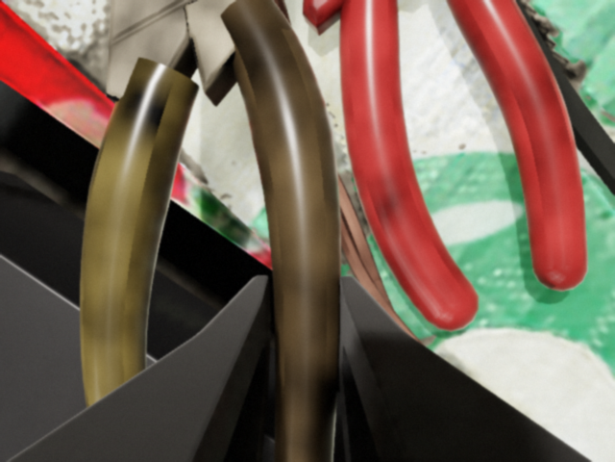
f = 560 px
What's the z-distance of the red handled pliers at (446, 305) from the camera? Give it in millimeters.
164
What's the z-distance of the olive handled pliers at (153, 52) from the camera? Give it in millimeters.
117
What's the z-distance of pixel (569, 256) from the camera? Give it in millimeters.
160
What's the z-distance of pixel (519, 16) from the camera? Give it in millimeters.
161
